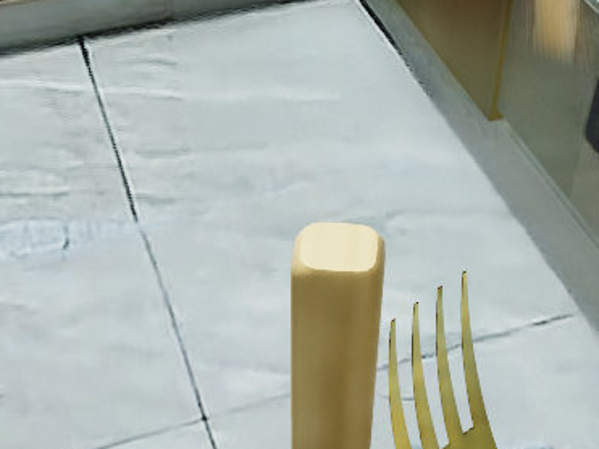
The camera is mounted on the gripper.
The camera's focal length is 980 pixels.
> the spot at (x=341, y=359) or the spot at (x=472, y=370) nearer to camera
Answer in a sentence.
It's the spot at (x=341, y=359).
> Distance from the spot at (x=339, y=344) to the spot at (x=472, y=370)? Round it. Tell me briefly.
Straight line: 14 cm.
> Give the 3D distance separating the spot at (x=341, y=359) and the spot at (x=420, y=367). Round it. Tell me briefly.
Approximately 13 cm.
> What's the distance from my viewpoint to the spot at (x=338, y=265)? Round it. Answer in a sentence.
Its depth is about 7 cm.
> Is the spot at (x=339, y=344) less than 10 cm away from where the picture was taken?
yep
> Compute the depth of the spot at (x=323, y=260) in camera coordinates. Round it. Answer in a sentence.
That's 7 cm.
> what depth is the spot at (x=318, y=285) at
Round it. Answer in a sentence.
The camera is 7 cm from the spot at (x=318, y=285).
